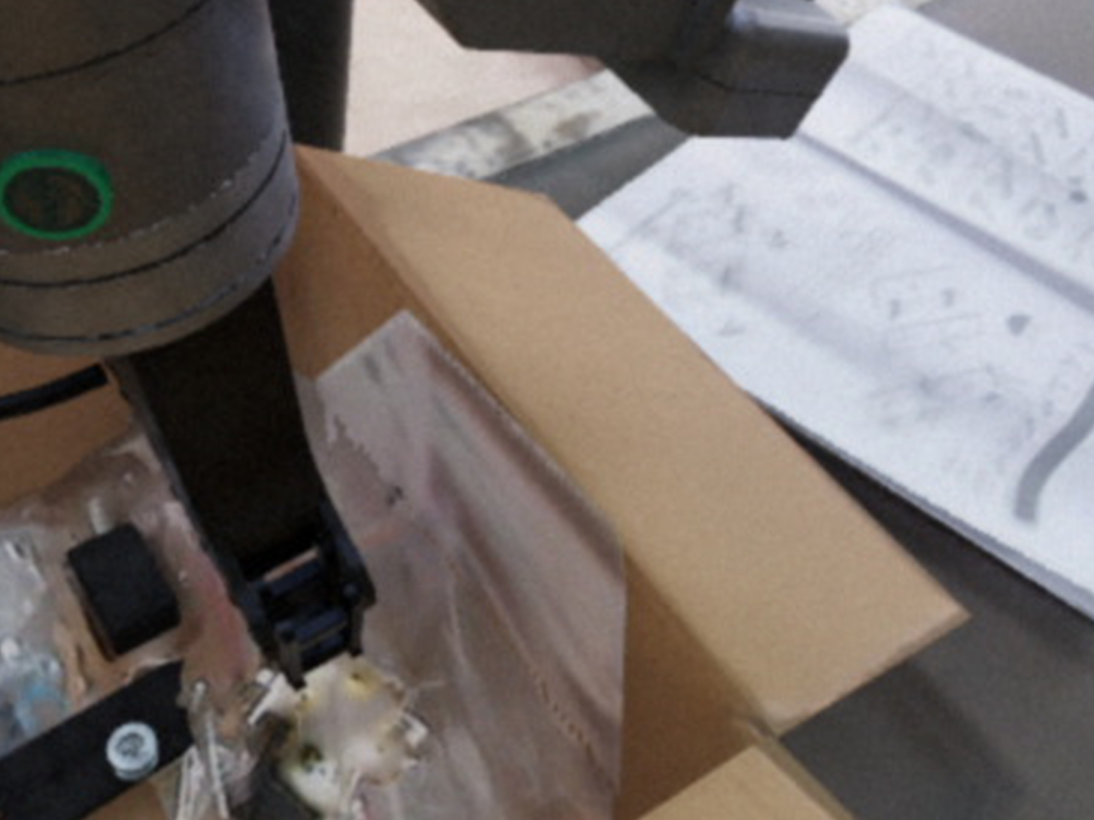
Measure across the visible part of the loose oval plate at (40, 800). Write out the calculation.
Real span ≈ 3.1 cm
Edge pixels: (51, 727), (101, 807)
Span in pixels = √((101 − 51)² + (807 − 727)²) = 94 px
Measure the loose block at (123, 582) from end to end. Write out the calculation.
Real span ≈ 4.0 cm
Edge pixels: (99, 534), (151, 639)
Span in pixels = √((151 − 99)² + (639 − 534)²) = 117 px
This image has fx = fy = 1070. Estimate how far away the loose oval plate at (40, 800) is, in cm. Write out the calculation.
Depth = focal length × real span ÷ span in pixels = 1070 × 3.1 ÷ 94 = 35.3 cm
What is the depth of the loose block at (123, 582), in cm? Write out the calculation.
Depth = focal length × real span ÷ span in pixels = 1070 × 4.0 ÷ 117 = 36.6 cm
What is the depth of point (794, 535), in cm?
32.6
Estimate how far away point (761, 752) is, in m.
0.247
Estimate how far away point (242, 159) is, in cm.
14.1
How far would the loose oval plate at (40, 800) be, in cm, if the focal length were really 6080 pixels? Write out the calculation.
Depth = focal length × real span ÷ span in pixels = 6080 × 3.1 ÷ 94 = 200.5 cm
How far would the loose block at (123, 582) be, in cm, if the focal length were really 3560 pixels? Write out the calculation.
Depth = focal length × real span ÷ span in pixels = 3560 × 4.0 ÷ 117 = 121.7 cm
